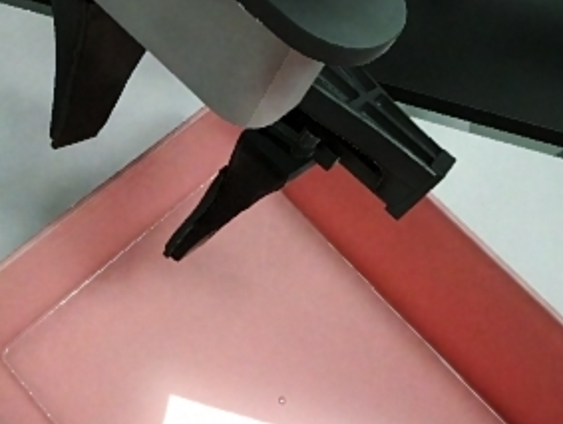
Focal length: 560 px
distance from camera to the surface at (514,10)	20 inches
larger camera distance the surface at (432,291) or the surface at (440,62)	the surface at (440,62)
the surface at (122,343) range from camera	13 inches
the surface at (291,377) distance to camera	14 inches
